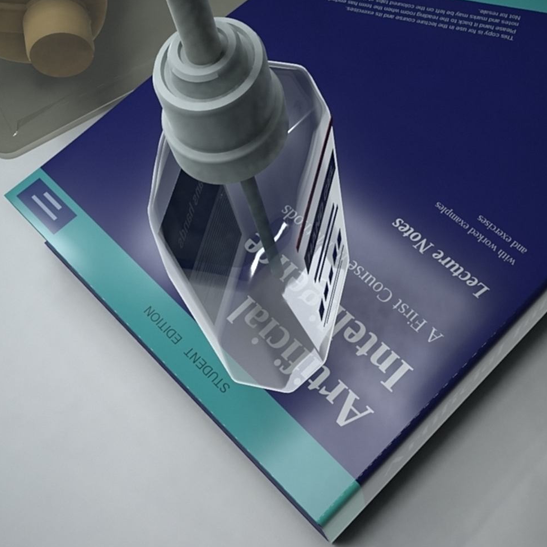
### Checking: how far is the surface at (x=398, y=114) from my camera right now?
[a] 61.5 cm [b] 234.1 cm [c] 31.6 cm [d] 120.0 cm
c

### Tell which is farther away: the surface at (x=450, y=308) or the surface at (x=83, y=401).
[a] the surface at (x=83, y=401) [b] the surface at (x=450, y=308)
a

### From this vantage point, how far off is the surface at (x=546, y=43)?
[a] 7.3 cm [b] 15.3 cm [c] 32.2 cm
c

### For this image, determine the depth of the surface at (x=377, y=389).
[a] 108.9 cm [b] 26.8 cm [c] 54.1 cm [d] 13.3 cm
b

